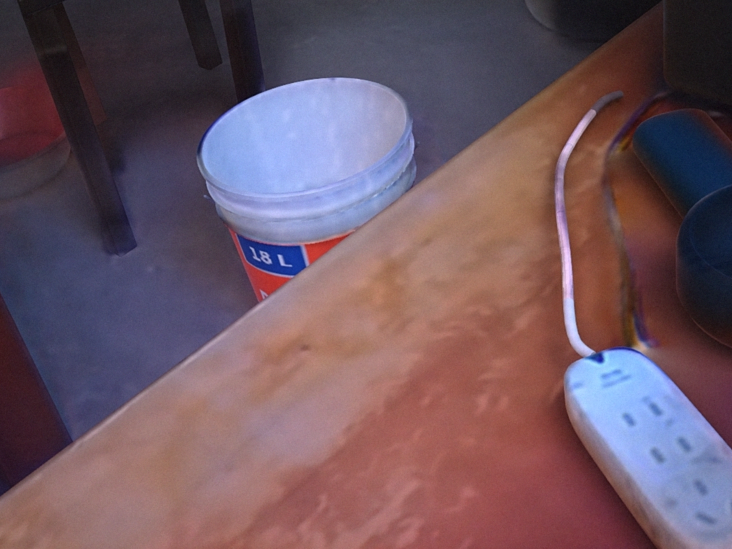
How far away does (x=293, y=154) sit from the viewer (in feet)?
5.435

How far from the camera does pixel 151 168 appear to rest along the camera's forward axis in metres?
2.067

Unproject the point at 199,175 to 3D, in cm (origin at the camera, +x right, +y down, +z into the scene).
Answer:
(-30.6, -18.2, 201.9)

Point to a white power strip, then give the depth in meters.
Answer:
(695,494), 0.436 meters

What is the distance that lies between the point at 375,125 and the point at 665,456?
1187 millimetres

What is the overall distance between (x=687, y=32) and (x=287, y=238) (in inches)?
32.36

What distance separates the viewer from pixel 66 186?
206.9 cm

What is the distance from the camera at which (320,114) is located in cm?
162.7

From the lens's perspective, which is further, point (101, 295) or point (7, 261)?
point (7, 261)

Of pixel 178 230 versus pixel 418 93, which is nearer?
pixel 178 230

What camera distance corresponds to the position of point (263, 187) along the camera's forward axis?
5.419 feet

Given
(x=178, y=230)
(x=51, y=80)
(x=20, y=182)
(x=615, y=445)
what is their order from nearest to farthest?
(x=615, y=445) → (x=51, y=80) → (x=178, y=230) → (x=20, y=182)

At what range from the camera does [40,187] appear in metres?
2.084

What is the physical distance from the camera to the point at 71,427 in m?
1.548

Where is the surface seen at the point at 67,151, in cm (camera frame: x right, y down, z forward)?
(-57.6, -23.8, 211.7)

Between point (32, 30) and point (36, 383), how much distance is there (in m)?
0.572

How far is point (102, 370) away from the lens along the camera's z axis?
1633mm

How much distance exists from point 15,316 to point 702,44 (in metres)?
1.363
